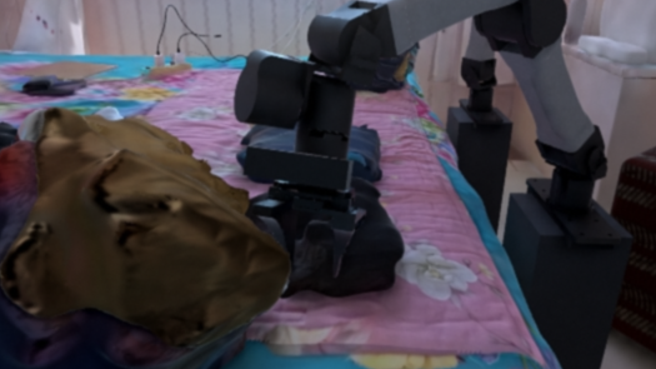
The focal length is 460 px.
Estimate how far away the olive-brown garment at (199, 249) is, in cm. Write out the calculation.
Actual span ≈ 22.1 cm
Edge pixels: (35, 202), (288, 275)
Span in the image = √((288 - 35)² + (275 - 202)²) = 263 px
Depth = focal length × actual span / span in the image = 460 × 22.1 / 263 = 38.7 cm
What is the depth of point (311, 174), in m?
0.386
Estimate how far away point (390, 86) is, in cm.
149.8
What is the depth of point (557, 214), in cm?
73.8
